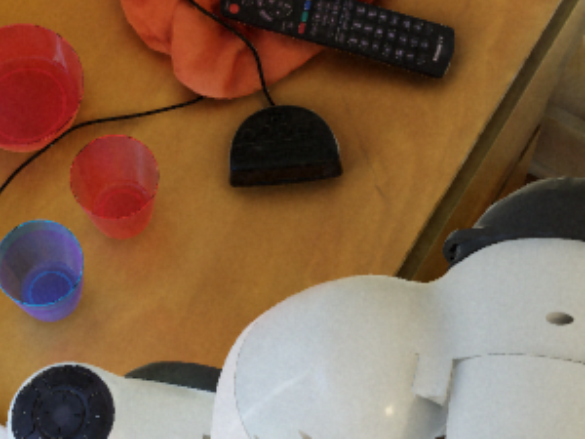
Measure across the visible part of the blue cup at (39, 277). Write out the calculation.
Physical size: about 8.6 cm
Edges: (39, 220), (39, 319)
Apparent size = 319 - 220 = 99 px
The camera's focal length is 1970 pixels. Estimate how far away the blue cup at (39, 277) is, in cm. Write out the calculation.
Distance = focal length * physical size / apparent size = 1970 * 8.6 / 99 = 171.1 cm
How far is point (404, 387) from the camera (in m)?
0.989
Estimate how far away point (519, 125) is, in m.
1.919
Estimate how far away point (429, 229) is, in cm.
177.8
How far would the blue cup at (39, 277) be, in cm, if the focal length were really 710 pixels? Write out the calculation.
Distance = focal length * physical size / apparent size = 710 * 8.6 / 99 = 61.7 cm
